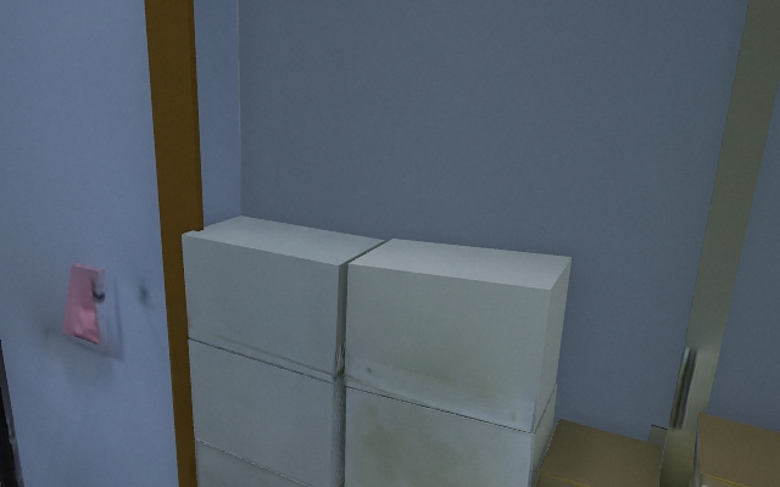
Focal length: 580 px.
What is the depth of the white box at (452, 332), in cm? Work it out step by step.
True span ≈ 29.4 cm
Endpoints: (346, 319), (560, 346)
Span in the image = sqrt((560 - 346)^2 + (346 - 319)^2) = 216 px
Distance = focal length * true span / span in the image = 580 * 29.4 / 216 = 78.9 cm
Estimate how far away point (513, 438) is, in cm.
74.7
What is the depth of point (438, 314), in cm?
74.9
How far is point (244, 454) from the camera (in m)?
0.979
